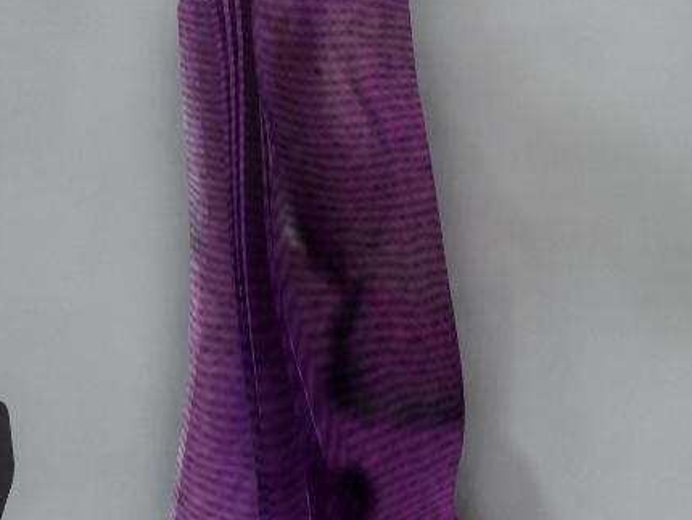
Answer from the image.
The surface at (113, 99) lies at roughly 17 cm from the camera.
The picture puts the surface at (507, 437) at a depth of 17 cm.
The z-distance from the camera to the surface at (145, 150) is 17 cm.
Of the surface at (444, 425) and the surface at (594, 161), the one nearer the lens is the surface at (444, 425).
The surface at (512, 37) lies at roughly 18 cm from the camera.
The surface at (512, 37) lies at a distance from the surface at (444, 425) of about 8 cm.
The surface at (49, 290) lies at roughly 17 cm from the camera.
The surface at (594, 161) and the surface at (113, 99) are 9 cm apart.
